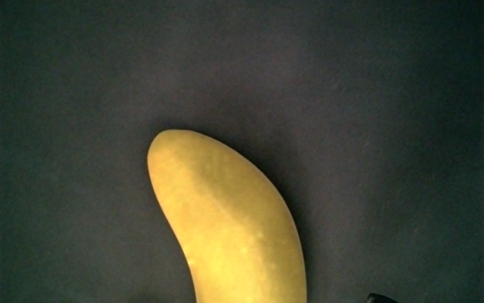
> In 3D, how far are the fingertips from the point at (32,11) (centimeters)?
9.4 centimeters
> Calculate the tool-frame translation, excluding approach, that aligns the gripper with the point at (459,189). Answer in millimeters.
59 millimeters right, 27 millimeters up
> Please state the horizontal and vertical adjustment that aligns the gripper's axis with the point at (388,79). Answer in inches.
1.4 inches right, 2.3 inches up
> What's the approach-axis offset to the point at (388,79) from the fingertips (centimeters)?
1.8 centimeters
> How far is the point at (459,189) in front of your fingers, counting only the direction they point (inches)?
0.7 inches
